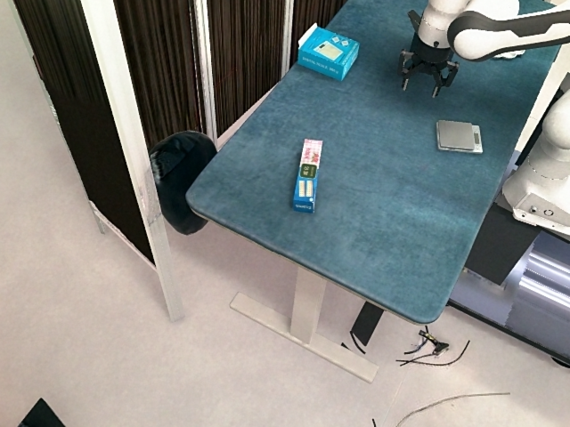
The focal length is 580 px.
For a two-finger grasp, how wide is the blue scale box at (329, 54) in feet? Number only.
0.6
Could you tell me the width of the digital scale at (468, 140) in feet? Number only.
0.4
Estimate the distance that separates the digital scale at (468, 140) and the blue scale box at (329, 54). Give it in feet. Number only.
1.6
